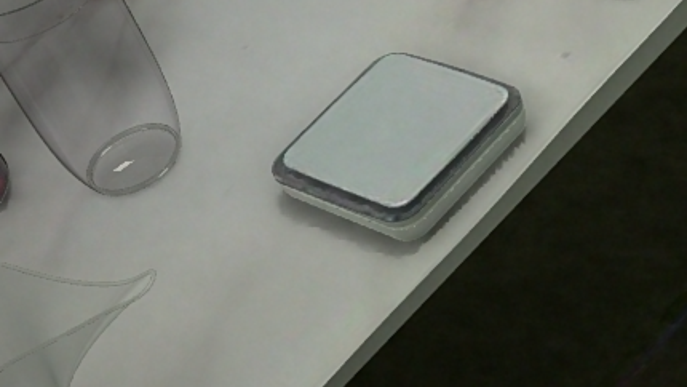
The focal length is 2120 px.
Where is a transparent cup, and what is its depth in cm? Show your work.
Location: (85, 72)
Edge pixels: (12, 95), (138, 28)
Span in pixels = √((138 − 12)² + (95 − 28)²) = 143 px
Real span ≈ 8.1 cm
Distance from the camera = focal length × real span / span in pixels = 2120 × 8.1 / 143 = 120.1 cm
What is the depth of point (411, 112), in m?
1.213
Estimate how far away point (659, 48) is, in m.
1.272
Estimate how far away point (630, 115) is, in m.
2.348
